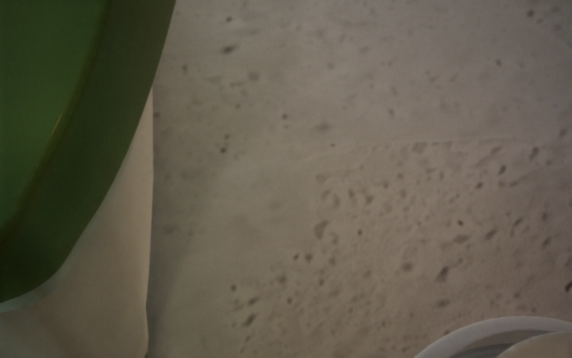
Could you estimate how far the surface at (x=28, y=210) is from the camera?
21.1 cm
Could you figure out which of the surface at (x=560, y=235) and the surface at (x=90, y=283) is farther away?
The surface at (x=560, y=235)
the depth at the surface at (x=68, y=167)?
21.9 cm
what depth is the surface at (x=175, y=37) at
46.9 cm
